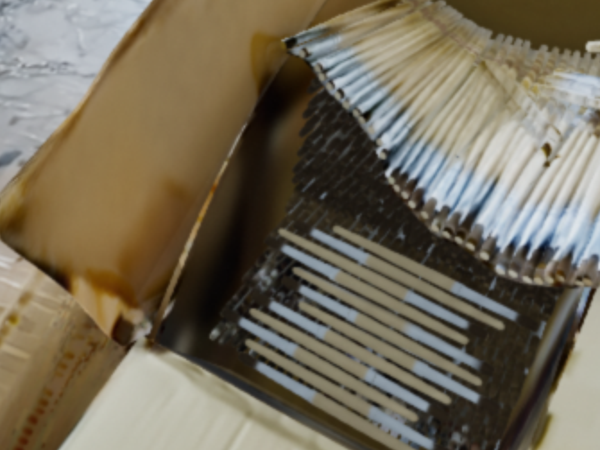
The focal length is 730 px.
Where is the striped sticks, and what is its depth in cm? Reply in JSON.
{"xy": [409, 332], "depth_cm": 41.4}
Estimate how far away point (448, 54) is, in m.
0.47
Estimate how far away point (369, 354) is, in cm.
41.2
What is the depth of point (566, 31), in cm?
47.1
